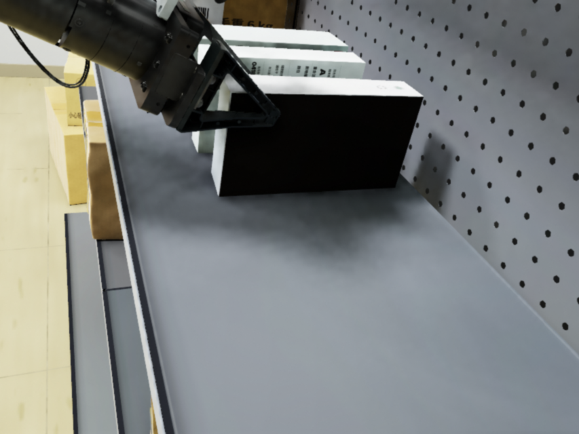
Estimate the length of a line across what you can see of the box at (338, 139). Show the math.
Actual span: about 17.8 cm
Edge pixels: (215, 134), (409, 142)
Span in the image = sqrt((409 - 215)^2 + (142 - 134)^2) = 194 px
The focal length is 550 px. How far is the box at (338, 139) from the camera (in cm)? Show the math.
Distance = focal length * actual span / span in the image = 550 * 17.8 / 194 = 50.5 cm
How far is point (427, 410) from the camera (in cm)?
31.8
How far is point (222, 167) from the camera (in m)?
0.46
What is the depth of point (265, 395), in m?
0.31
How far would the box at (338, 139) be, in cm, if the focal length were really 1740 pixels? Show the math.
Distance = focal length * actual span / span in the image = 1740 * 17.8 / 194 = 159.6 cm
